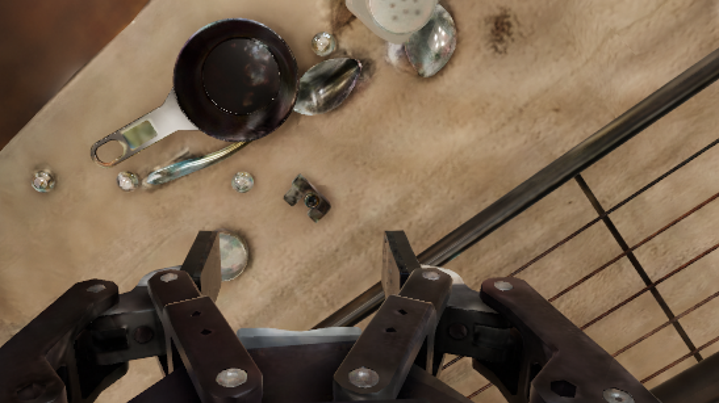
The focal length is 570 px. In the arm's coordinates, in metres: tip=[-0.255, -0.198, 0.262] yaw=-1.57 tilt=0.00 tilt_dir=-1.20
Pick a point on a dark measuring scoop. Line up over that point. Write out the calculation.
Dark measuring scoop: at (253, 71)
Going straight down, the gripper lands at: (303, 117)
Gap right in the picture ≈ -0.039 m
Gap up in the picture ≈ 0.037 m
Picture right, in the arm's axes = (cos(yaw), sin(yaw)) = (cos(-1.57), sin(-1.57)) = (0.001, -1.000)
Picture up, in the arm's axes = (-sin(yaw), cos(yaw)) = (1.000, 0.001)
Move = gap right * picture right + gap up * picture up = -0.039 * (0.001, -1.000) + 0.037 * (1.000, 0.001) = (0.037, 0.039) m
Goal = tip + move = (-0.255, -0.198) + (0.037, 0.039) = (-0.218, -0.159) m
Length of the move = sqrt(0.037^2 + 0.039^2) = 0.054 m
Lined up already (within 0.02 m)? 0.054 >= 0.02, so no
